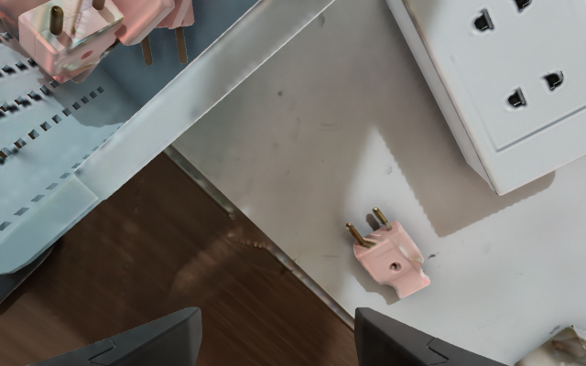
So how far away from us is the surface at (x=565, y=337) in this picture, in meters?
0.282 meters
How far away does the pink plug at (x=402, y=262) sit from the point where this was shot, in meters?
0.255 meters
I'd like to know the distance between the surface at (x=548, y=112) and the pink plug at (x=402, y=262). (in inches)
4.4 inches
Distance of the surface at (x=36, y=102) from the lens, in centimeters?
17.6 centimeters
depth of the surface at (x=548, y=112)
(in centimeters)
19.2 centimeters
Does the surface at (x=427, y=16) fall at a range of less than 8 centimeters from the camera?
no
